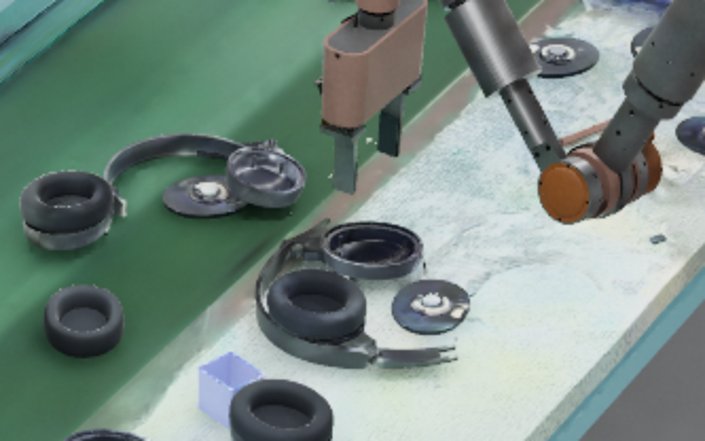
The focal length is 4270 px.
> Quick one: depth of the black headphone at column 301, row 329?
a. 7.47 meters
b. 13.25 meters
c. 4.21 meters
c.
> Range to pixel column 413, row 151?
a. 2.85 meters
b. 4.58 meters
b.
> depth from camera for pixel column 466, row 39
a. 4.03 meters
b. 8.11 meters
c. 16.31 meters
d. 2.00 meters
a.
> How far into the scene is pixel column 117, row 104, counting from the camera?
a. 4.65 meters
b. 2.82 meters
a.
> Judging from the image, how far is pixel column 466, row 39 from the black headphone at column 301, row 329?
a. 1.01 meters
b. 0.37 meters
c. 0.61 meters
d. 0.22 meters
b.
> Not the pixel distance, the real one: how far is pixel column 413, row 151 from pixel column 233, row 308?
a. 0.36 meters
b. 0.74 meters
a.
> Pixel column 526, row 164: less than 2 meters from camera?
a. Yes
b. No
b.
